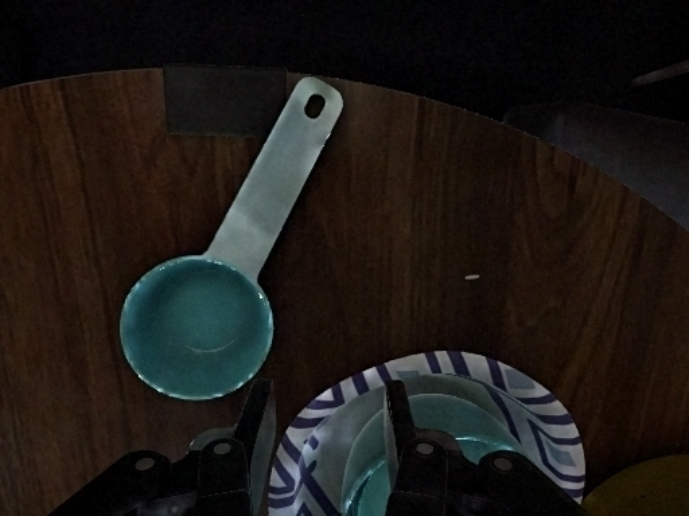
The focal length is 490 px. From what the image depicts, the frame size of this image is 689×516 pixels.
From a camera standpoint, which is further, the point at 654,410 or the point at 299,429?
the point at 654,410

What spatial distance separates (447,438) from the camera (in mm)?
141

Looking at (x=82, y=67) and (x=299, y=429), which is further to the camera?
(x=82, y=67)

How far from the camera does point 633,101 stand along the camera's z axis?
4.220ft

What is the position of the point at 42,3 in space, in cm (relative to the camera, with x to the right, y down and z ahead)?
(-70.1, -59.2, 113.8)

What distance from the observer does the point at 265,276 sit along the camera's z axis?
231mm

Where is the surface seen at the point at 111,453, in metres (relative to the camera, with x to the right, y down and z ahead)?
(-0.121, 0.101, 0.254)

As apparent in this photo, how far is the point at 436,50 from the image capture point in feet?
4.005

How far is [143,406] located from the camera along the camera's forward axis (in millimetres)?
247

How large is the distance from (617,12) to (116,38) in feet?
4.024

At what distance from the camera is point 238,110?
20.7 centimetres

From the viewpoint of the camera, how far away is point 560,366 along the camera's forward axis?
25.4 centimetres

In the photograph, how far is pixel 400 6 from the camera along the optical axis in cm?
118.7

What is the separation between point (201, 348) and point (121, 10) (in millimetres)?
1204

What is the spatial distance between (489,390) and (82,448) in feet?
0.684

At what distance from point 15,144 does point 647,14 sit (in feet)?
4.828

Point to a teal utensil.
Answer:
(211, 293)

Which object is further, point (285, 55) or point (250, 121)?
point (285, 55)
